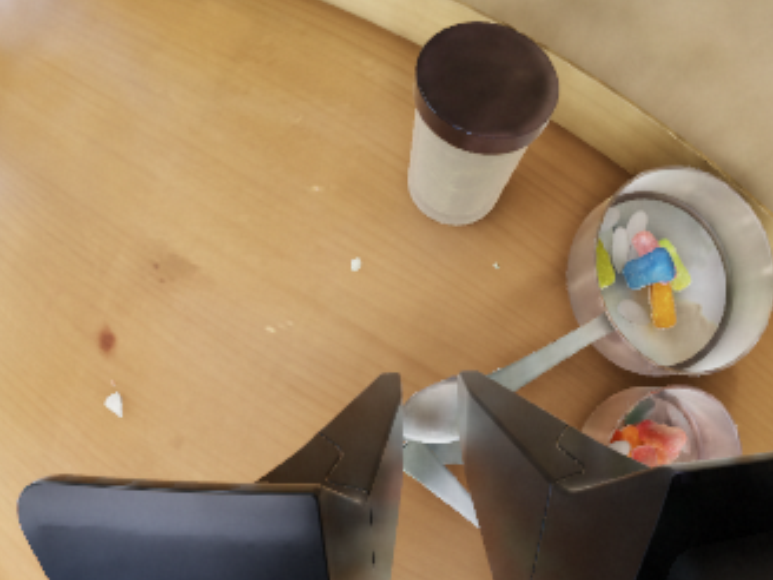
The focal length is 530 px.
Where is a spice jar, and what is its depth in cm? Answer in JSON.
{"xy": [441, 175], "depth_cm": 17.6}
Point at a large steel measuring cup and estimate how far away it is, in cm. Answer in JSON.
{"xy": [703, 213], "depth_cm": 21.2}
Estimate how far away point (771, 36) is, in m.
0.117
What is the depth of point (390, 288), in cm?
22.3
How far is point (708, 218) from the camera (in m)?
0.212
